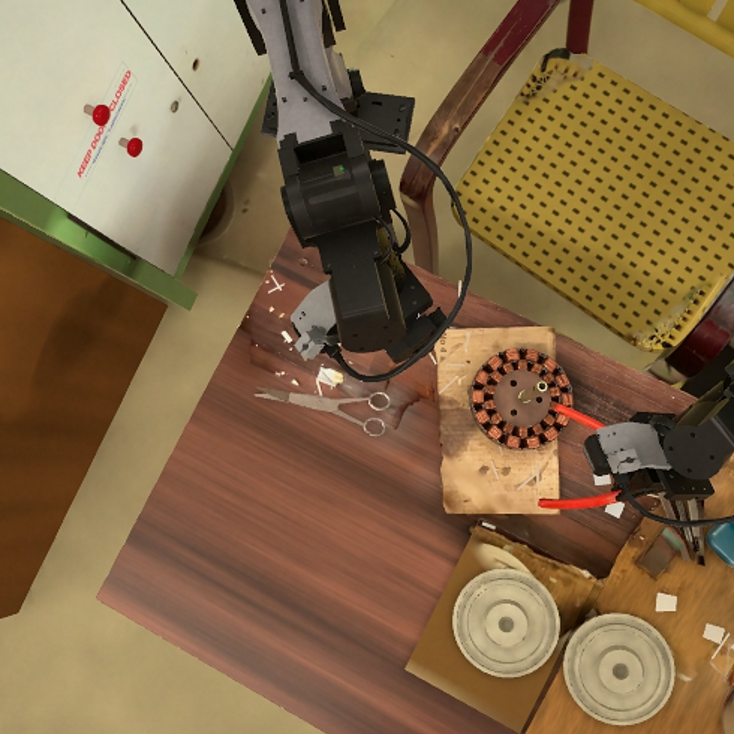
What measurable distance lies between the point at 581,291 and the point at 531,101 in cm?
34.6

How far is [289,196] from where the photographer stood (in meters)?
0.657

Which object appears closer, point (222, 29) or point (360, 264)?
point (360, 264)

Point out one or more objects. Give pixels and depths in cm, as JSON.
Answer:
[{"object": "red handled pliers", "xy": [565, 505], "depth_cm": 98.6}, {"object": "armchair", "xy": [652, 195], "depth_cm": 141.9}, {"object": "silver steel scissors", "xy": [306, 402], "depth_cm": 115.2}, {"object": "copper wound motor core", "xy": [496, 417], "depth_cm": 107.9}]

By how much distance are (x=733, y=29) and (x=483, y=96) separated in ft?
1.285

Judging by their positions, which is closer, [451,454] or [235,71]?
[451,454]

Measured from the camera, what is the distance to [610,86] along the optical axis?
57.05 inches

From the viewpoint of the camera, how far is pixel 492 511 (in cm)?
110.7

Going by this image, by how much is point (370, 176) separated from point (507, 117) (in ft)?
2.878

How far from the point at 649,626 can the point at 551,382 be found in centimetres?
32.9

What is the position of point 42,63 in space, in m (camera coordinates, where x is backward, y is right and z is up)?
(-1.145, -0.439, 0.411)

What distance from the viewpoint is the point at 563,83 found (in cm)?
146.1

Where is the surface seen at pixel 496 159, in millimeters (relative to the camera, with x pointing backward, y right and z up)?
(-1460, 225, 359)

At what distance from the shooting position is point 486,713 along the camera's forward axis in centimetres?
107.5

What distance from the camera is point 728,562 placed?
104.6 centimetres

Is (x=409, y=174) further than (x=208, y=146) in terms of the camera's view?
No

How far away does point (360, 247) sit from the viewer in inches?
27.39

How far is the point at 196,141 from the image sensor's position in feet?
5.440
